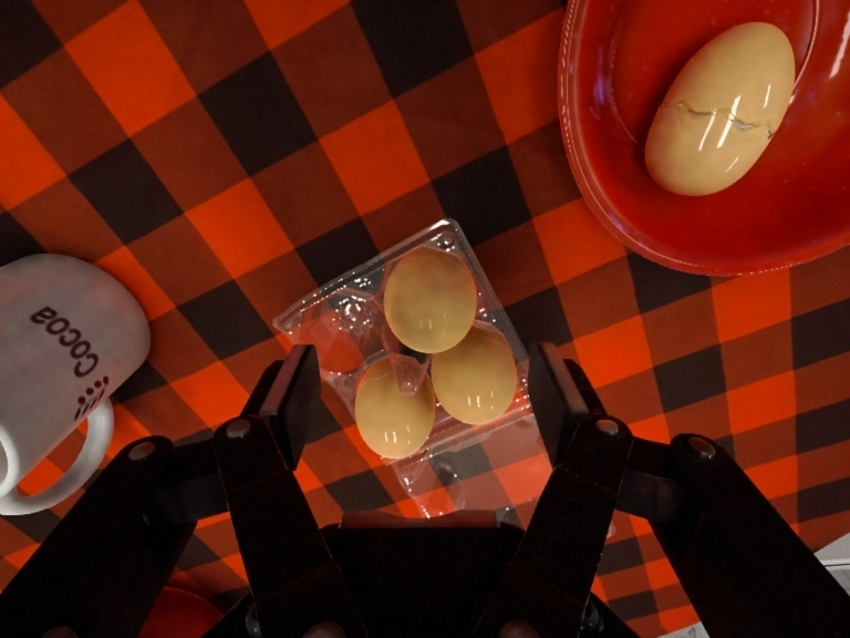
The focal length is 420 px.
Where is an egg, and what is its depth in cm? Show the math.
Location: (436, 284)
Opposite edges: (385, 289), (475, 313)
Size in pixels = √((475 − 385)² + (313 − 289)²) = 93 px
True size ≈ 4.2 cm
Depth = focal length × true size / size in pixels = 420 × 4.2 / 93 = 19.0 cm
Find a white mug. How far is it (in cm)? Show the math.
Location: (96, 343)
Opposite edges: (75, 258), (75, 490)
Size in pixels = 490 − 258 = 232 px
True size ≈ 12.7 cm
Depth = focal length × true size / size in pixels = 420 × 12.7 / 232 = 23.0 cm
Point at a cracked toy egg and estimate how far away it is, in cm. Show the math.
Location: (749, 58)
Opposite edges: (723, 113), (744, 23)
Size in pixels = √((744 − 723)² + (113 − 23)²) = 92 px
True size ≈ 3.5 cm
Depth = focal length × true size / size in pixels = 420 × 3.5 / 92 = 16.0 cm
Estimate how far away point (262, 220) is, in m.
0.222
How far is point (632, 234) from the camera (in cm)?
16.9
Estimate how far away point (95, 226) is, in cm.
22.3
